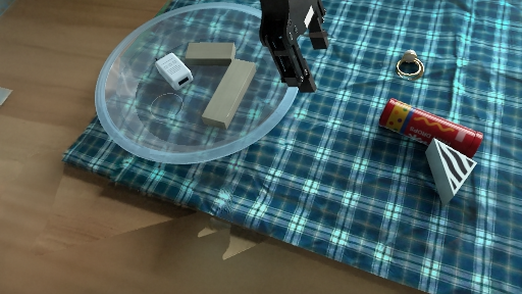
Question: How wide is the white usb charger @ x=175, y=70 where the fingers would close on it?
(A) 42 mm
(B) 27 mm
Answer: B

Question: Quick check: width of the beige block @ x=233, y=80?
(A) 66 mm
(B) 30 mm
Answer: B

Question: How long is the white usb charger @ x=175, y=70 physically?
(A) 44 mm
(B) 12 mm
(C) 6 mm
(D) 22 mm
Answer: A

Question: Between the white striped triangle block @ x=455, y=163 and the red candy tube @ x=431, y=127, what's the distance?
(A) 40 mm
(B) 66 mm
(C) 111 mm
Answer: A

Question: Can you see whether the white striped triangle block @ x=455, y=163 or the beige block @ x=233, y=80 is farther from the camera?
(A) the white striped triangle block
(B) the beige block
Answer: B

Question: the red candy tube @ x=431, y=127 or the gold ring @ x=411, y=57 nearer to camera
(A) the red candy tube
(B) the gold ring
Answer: A

